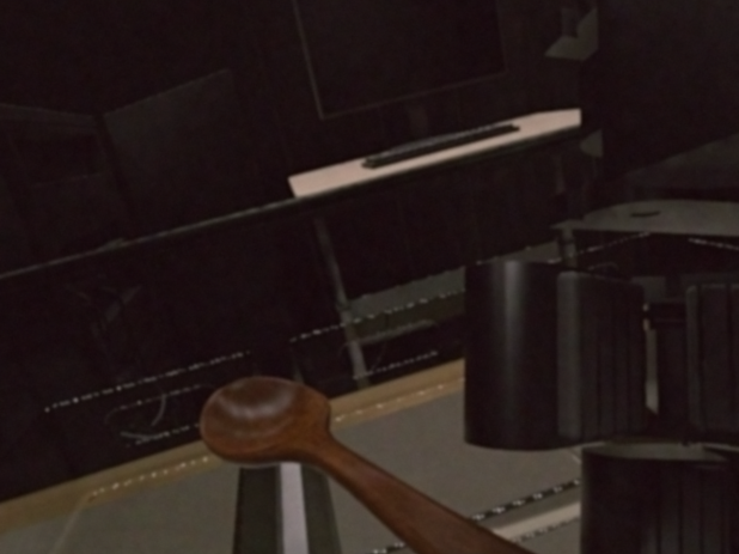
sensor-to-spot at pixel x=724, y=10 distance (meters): 0.039
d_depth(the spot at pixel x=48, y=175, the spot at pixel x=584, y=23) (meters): 1.301
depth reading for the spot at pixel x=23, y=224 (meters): 1.113
